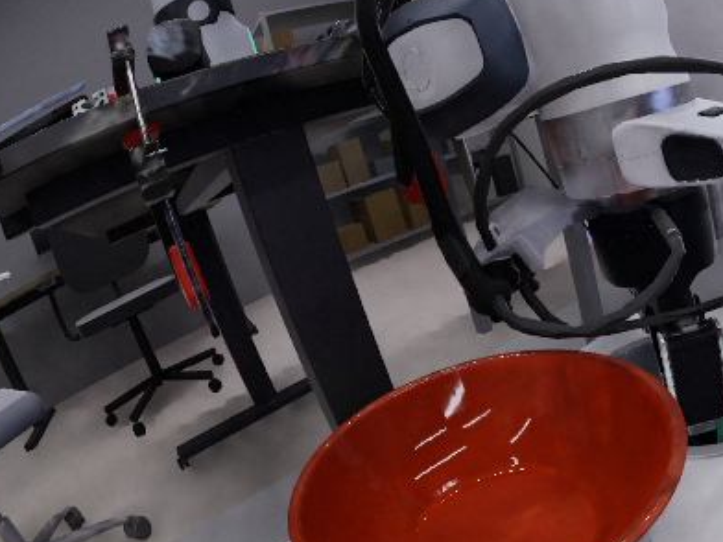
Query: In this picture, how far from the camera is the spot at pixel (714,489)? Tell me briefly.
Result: The depth is 184 millimeters.
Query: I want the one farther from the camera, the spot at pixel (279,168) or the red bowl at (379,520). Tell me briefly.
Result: The spot at pixel (279,168) is the more distant one.
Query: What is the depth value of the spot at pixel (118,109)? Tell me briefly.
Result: 347 millimeters or so.
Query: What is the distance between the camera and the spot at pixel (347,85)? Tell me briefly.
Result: The spot at pixel (347,85) sits about 524 millimeters away.
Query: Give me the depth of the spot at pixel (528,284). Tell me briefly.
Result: About 229 millimeters.
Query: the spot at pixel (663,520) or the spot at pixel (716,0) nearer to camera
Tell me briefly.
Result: the spot at pixel (663,520)
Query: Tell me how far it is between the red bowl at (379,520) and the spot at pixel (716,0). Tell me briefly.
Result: The distance is about 406 millimeters.
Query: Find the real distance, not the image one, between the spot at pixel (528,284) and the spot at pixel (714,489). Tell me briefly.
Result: Just about 142 millimeters.
